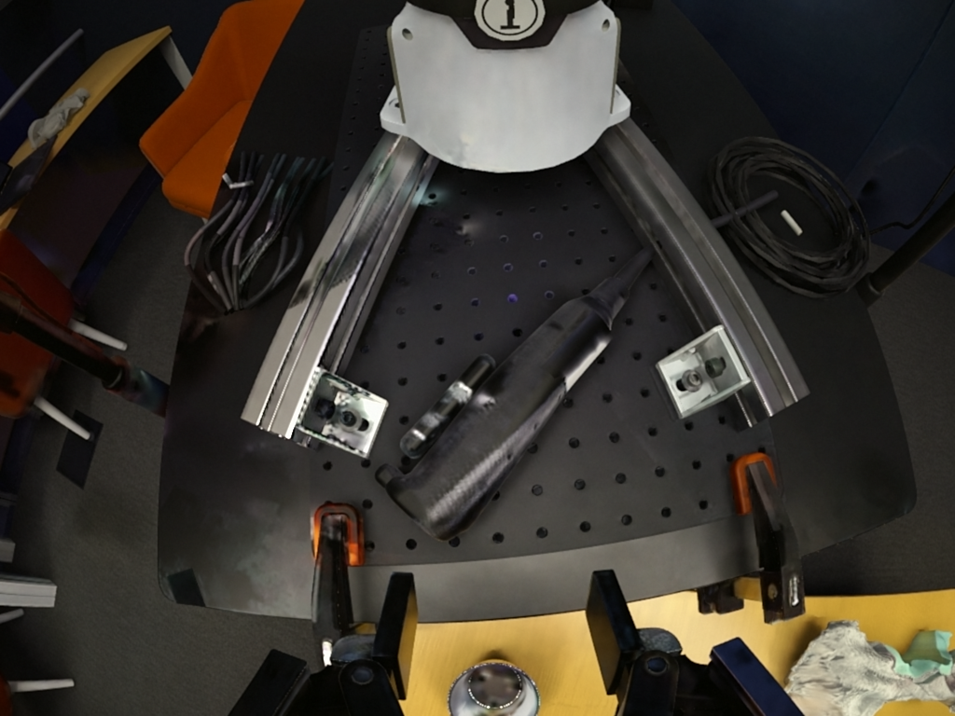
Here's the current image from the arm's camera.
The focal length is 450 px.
[INFO] L/R offset from the gripper to the spot at pixel (x=440, y=91): Left: 3 centimetres
[INFO] distance from fingertips to the spot at pixel (x=700, y=641): 37 centimetres
[INFO] the spot at pixel (x=283, y=428) side relative to gripper (left/right): Left
[INFO] wrist-cam vertical offset from the gripper axis to the spot at pixel (x=283, y=428): Up: 1 centimetre
